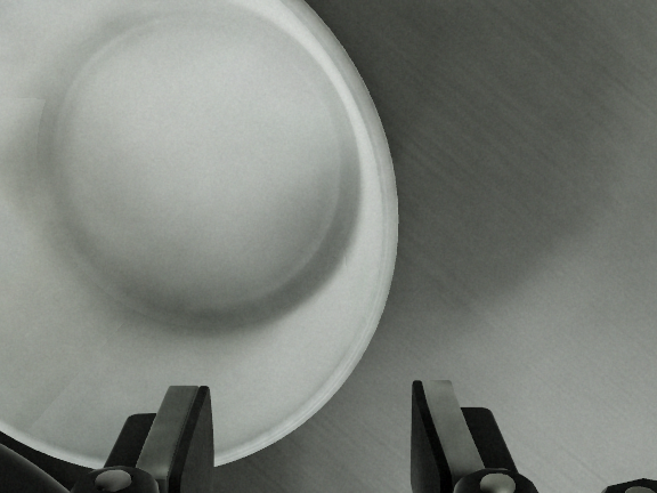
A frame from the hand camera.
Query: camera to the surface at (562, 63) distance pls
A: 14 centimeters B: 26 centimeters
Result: B
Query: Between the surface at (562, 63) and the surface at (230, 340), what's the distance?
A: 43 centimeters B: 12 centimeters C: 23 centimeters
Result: B
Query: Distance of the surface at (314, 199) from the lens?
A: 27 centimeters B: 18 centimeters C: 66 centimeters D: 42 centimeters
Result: A
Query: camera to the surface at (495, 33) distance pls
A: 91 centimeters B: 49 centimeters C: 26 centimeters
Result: C
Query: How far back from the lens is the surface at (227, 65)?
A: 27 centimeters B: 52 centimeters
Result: A
